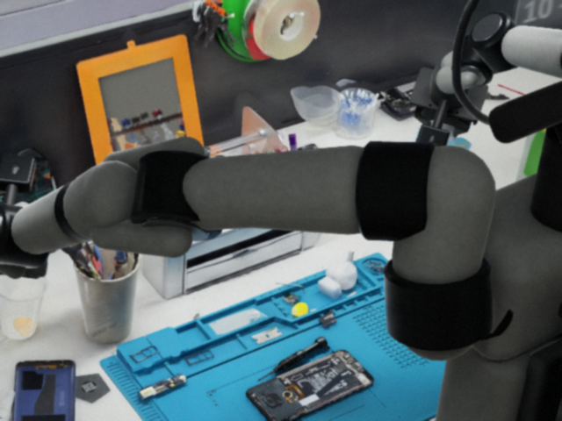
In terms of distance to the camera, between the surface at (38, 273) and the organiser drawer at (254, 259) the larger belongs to the organiser drawer at (254, 259).
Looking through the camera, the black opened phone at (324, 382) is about 1.87 m away.
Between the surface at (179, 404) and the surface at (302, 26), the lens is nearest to the surface at (179, 404).
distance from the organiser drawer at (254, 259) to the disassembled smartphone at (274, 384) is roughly 0.24 m
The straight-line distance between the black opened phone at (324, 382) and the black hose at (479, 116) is 0.40 m.
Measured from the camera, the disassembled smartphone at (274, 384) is 1.86 m away.
